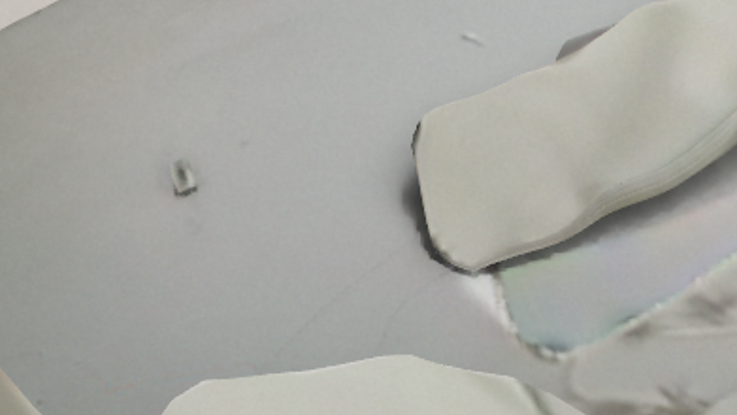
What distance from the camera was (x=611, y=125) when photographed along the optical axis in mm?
479

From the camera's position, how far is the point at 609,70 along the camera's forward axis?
0.49 metres

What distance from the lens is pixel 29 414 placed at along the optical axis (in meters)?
0.30

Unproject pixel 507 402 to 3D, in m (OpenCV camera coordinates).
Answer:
(0.041, 0.057, 0.350)

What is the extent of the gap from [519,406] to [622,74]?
190mm

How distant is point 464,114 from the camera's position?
469 mm

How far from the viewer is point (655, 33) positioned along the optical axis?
19.53 inches

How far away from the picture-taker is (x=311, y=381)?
0.33 metres

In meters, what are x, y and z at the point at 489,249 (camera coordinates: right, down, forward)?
(0.046, 0.016, 0.454)

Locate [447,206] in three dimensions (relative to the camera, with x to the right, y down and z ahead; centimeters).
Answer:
(3.1, 0.0, 46.5)

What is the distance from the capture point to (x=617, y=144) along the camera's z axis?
47.4cm

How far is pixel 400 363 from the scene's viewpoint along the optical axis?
335mm

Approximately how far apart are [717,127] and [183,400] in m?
0.25

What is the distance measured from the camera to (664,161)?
0.46 m
